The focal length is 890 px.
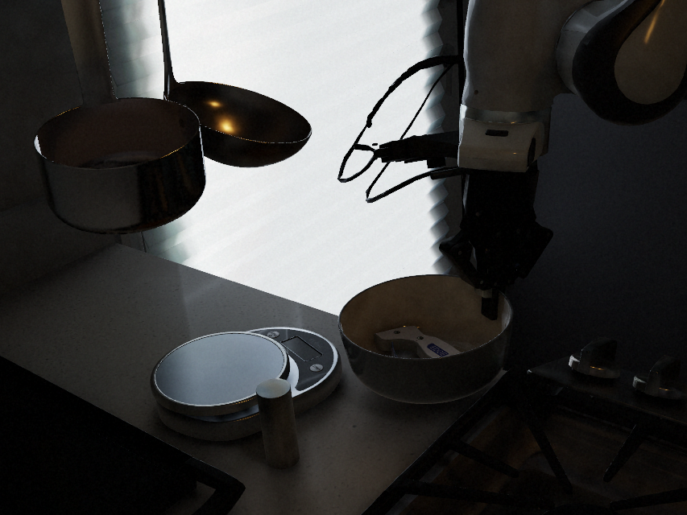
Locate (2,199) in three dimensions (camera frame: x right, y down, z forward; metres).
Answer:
(-0.459, -0.079, 1.201)

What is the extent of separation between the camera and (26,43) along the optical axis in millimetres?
1178

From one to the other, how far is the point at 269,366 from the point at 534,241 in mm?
305

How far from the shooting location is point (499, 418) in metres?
0.859

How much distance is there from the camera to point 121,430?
2.841 ft

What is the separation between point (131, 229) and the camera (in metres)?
0.390

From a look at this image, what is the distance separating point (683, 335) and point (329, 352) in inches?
53.92

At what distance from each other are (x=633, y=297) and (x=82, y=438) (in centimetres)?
156.6

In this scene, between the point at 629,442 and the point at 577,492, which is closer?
the point at 629,442

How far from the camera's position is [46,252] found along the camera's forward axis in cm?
124.9

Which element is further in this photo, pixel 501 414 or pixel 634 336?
pixel 634 336

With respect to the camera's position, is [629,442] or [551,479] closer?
[629,442]

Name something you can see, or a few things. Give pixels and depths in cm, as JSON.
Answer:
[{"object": "small silver cylinder", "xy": [282, 447], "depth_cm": 81.8}, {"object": "silver kitchen scale", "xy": [229, 379], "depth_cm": 90.0}, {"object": "range knob", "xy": [590, 360], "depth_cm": 87.5}, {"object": "hanging ladle", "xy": [227, 130], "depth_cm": 48.4}, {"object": "hanging measuring cup", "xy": [129, 154], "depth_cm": 44.8}]

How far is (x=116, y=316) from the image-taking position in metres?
1.126

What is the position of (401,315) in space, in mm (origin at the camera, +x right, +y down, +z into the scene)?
(65, 65, 990)

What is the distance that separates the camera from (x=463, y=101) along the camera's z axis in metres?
0.853

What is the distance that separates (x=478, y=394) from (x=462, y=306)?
0.358 feet

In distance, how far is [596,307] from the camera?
2190 millimetres
